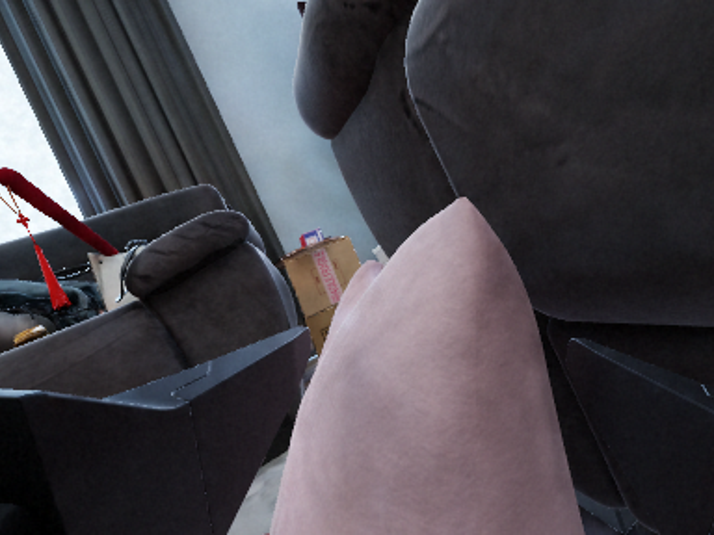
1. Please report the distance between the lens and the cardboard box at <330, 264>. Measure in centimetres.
roughly 103.0 centimetres
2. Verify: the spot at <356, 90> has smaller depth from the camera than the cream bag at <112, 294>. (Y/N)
Y
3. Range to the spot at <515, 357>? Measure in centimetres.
roughly 7.3 centimetres
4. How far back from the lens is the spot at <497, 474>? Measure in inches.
roughly 2.8 inches
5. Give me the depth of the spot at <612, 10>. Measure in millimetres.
roughly 80 millimetres
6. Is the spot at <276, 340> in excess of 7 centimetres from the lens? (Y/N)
Y
